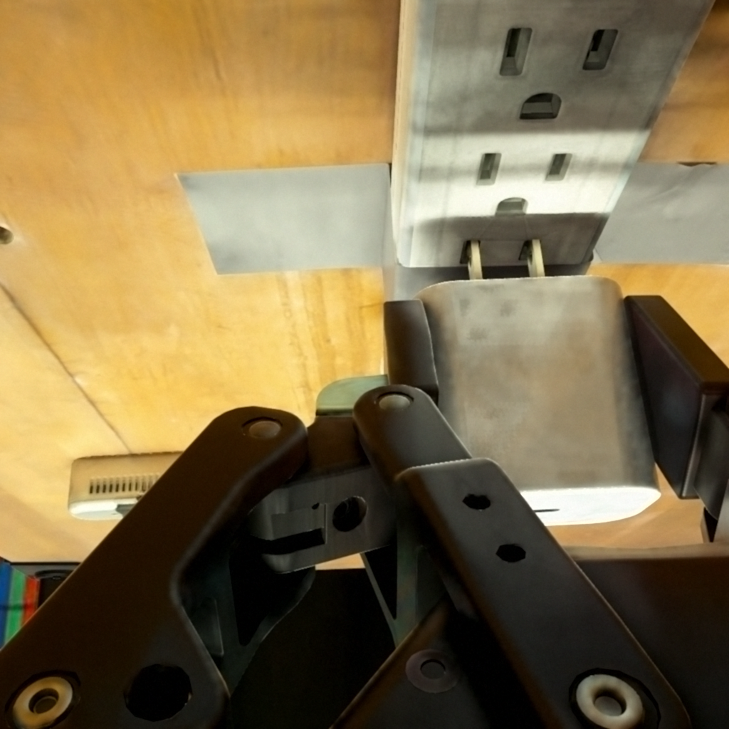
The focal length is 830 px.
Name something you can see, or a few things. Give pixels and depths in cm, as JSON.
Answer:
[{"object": "duct tape", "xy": [359, 232], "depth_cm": 21.7}]

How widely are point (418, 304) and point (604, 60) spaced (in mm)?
52

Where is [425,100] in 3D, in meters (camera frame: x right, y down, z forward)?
(0.010, -0.042, 0.132)

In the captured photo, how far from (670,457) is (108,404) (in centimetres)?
23.6

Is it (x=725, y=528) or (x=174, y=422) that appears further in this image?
(x=174, y=422)

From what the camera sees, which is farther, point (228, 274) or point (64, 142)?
point (228, 274)

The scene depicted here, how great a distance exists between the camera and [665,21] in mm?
119

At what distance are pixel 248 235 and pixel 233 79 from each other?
0.06m

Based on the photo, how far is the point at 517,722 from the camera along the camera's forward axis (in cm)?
7.1

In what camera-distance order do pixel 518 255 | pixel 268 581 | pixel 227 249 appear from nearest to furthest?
1. pixel 268 581
2. pixel 518 255
3. pixel 227 249

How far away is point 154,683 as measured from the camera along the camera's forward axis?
0.251 ft

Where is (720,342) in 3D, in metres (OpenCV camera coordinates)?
(0.126, -0.008, 0.294)

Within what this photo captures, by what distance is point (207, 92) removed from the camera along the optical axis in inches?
6.57

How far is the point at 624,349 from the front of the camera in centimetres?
15.2

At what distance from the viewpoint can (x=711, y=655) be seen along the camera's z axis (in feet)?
0.26

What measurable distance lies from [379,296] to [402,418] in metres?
0.14

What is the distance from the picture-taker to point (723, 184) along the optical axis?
20.4 centimetres

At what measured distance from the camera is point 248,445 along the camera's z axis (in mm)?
108
